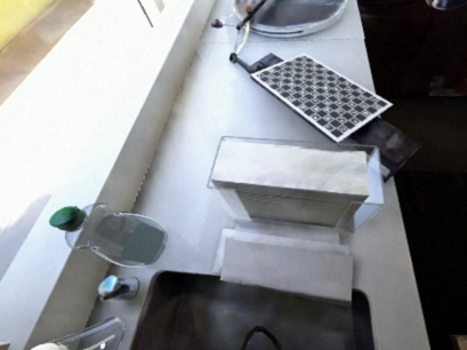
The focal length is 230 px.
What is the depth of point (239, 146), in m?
0.378
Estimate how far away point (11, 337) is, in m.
0.330
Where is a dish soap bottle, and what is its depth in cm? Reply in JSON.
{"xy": [107, 229], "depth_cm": 33.1}
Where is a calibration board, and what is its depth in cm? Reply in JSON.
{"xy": [305, 93], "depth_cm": 55.2}
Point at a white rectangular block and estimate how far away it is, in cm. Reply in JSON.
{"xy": [291, 277], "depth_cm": 41.4}
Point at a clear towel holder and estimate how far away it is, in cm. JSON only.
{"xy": [373, 204], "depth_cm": 31.3}
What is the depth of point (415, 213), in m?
1.290
